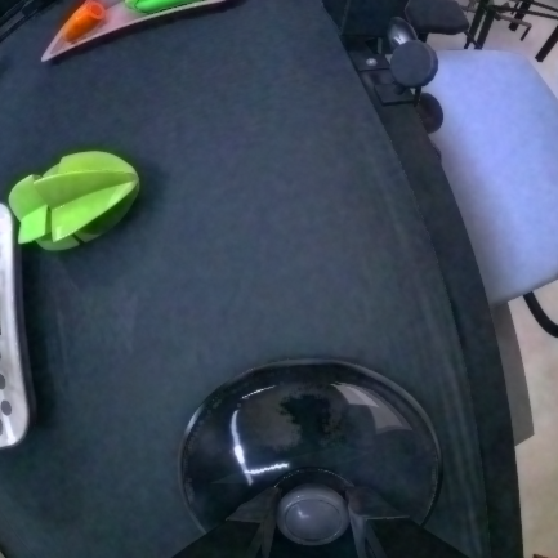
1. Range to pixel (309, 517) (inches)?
~3.4 inches
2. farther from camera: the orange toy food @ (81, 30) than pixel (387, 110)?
yes
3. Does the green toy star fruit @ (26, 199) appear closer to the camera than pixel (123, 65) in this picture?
yes
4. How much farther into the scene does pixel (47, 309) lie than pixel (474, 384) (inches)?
~1.2 inches
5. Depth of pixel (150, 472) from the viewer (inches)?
~4.9 inches
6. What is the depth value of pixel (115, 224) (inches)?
~5.7 inches
